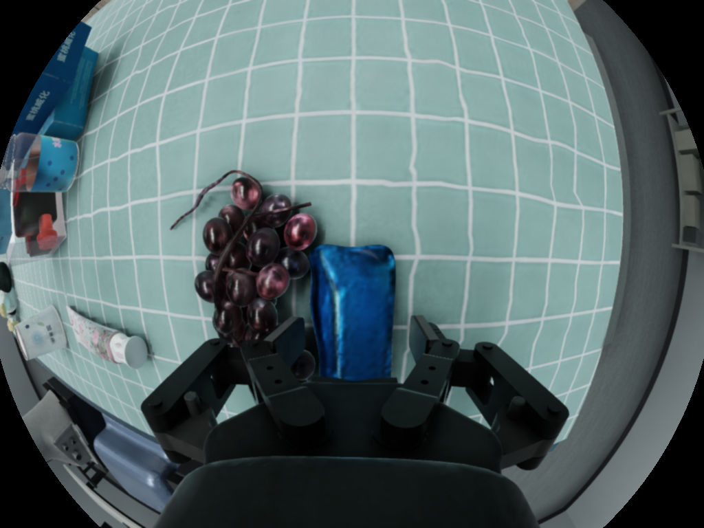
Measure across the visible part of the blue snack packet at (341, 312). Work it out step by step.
Actual size ≈ 5.2 cm
Endpoints: (310, 312), (393, 312)
Apparent size = 393 - 310 = 83 px
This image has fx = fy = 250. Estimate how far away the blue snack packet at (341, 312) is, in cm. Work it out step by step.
Distance from the camera = focal length * actual size / apparent size = 250 * 5.2 / 83 = 15.7 cm
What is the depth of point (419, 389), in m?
0.067
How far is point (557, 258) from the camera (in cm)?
15.4
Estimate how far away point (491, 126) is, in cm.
14.1
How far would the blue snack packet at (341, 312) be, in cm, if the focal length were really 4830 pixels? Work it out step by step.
Distance from the camera = focal length * actual size / apparent size = 4830 * 5.2 / 83 = 302.6 cm
